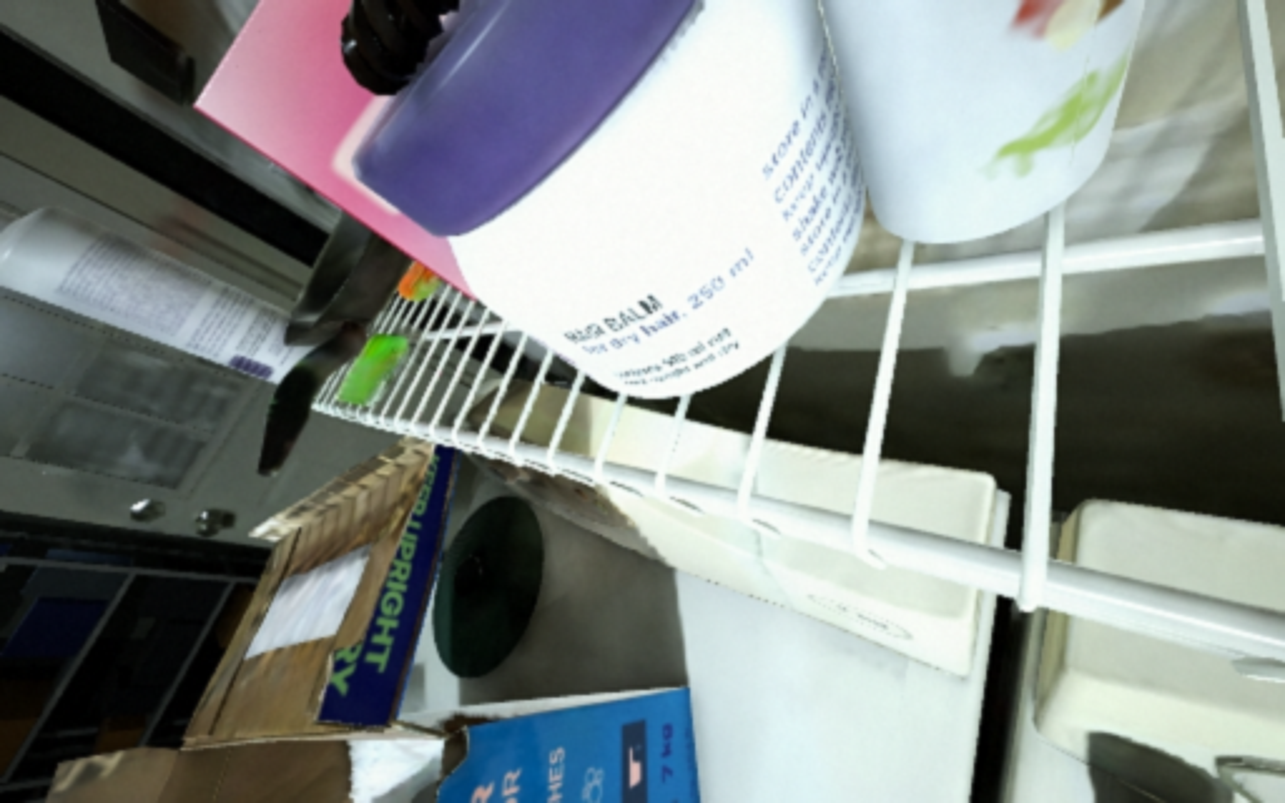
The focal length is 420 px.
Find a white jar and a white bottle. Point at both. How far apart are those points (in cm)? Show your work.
White jar: at (663, 219), depth ≈ 7.2 cm
White bottle: at (69, 277), depth ≈ 33.7 cm
Gap in the image plane ≈ 47.0 cm
Depth gap = 33.7 - 7.2 = 26.5 cm
Total distance = √(gap in the image plane² + depth gap²) = √(47.0² + 26.5²) = 54.0 cm
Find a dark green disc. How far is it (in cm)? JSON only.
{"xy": [488, 626], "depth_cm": 55.4}
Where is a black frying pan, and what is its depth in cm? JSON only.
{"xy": [335, 282], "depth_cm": 46.9}
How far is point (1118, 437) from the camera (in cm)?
60.2
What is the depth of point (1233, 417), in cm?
48.6
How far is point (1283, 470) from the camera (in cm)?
54.9
